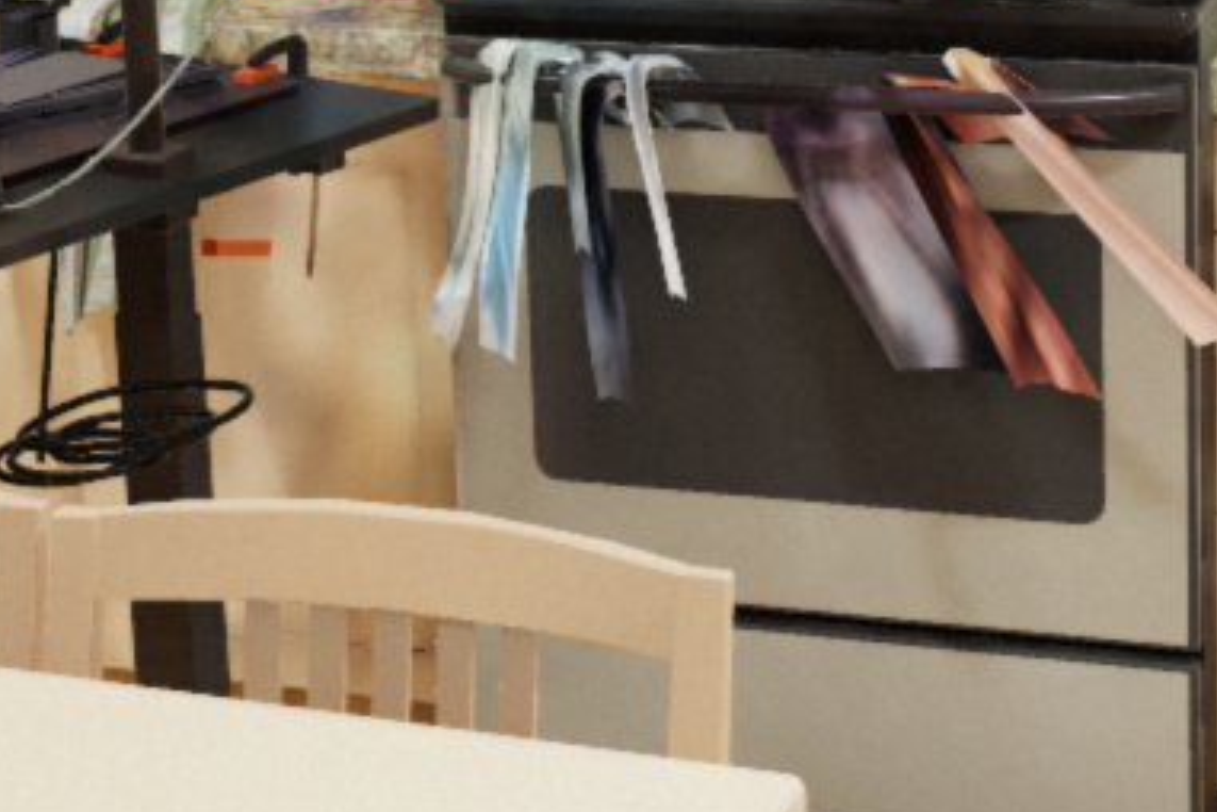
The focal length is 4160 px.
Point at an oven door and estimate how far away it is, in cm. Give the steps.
Position in the image: (921, 442)
Edges: (434, 305), (1200, 358)
Span in pixels = √((1200 − 434)² + (358 − 305)²) = 768 px
Physical span ≈ 74.4 cm
Depth = focal length × physical span ÷ span in pixels = 4160 × 74.4 ÷ 768 = 403.0 cm
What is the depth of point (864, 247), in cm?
403.5
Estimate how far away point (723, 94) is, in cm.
403.7
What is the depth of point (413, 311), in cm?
438.4
